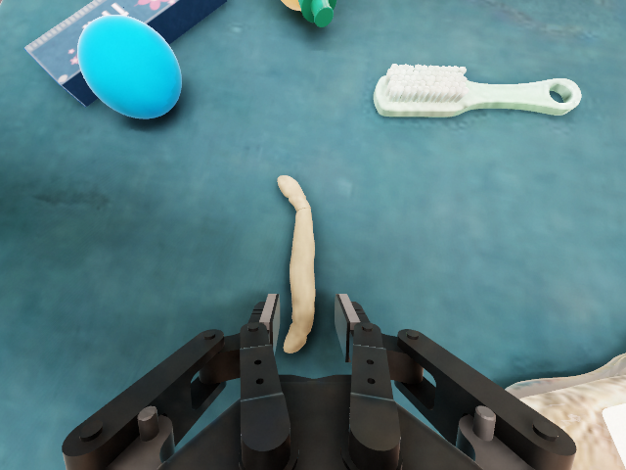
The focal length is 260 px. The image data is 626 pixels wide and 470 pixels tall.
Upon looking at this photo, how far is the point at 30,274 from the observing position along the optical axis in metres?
0.179

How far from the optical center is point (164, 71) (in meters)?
0.172

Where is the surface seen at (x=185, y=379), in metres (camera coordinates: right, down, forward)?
(-0.046, 0.051, 0.090)

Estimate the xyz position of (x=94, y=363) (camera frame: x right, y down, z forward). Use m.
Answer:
(-0.149, 0.087, 0.169)

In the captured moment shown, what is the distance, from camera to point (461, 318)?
0.188 m

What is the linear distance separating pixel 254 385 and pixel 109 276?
0.167 m

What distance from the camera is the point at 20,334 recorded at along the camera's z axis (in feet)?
0.559

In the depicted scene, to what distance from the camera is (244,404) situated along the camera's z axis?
0.225ft

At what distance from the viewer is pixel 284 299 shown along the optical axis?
0.606ft

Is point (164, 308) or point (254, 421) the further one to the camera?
point (164, 308)

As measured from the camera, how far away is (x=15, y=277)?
0.178 metres

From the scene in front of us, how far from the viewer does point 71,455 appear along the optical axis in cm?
6.1

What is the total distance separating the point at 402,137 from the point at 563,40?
0.178 metres

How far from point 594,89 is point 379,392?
1.036 ft

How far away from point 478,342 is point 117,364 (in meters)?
0.247

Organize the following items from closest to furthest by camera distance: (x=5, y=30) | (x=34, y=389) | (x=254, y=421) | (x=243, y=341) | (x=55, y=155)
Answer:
(x=254, y=421), (x=243, y=341), (x=34, y=389), (x=55, y=155), (x=5, y=30)

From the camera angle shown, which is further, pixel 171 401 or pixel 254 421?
pixel 171 401
